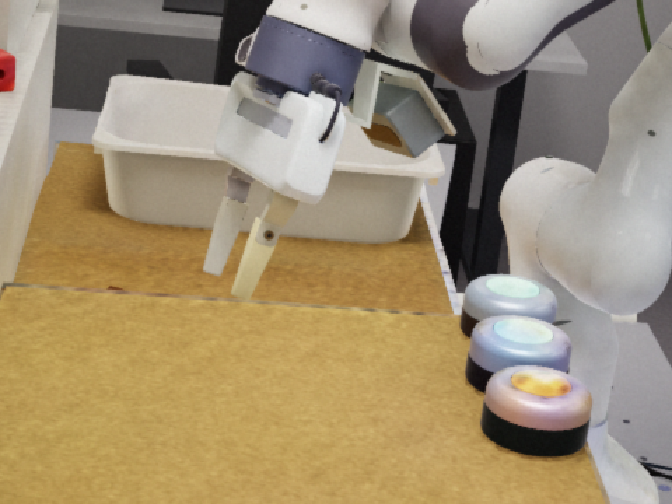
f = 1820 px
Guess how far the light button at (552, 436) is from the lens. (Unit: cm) 118 centimetres
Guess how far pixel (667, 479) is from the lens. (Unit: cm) 209 centimetres
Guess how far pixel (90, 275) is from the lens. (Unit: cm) 195 centimetres
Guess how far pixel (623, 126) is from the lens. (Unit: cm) 177 centimetres
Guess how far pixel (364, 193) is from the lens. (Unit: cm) 210 centimetres
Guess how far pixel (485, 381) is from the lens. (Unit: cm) 126 centimetres
